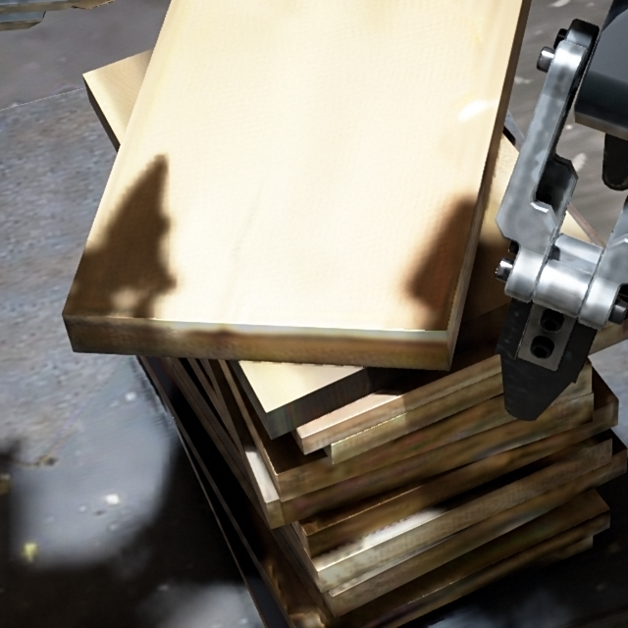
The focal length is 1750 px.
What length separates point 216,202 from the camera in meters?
0.527

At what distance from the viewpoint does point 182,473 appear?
650 millimetres

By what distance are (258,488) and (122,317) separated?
74mm

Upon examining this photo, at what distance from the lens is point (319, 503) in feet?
1.764

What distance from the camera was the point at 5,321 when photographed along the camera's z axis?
71.3 centimetres

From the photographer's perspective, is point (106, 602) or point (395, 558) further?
point (106, 602)

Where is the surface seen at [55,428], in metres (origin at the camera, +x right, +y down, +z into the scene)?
(-0.099, 0.044, 0.671)

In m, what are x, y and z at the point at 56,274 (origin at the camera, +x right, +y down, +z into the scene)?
(-0.107, -0.017, 0.728)

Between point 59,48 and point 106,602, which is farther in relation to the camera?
point 59,48

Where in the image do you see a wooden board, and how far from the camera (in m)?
[280,411], 0.494 m

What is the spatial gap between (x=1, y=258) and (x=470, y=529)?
268 mm

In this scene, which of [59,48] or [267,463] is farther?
[59,48]

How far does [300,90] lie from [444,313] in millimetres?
109

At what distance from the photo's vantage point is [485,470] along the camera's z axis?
0.554 metres

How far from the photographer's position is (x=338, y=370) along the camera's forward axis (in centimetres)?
50.0

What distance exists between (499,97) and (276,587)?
179 mm

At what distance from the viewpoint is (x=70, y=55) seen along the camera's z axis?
862mm

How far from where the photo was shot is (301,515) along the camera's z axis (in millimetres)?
539
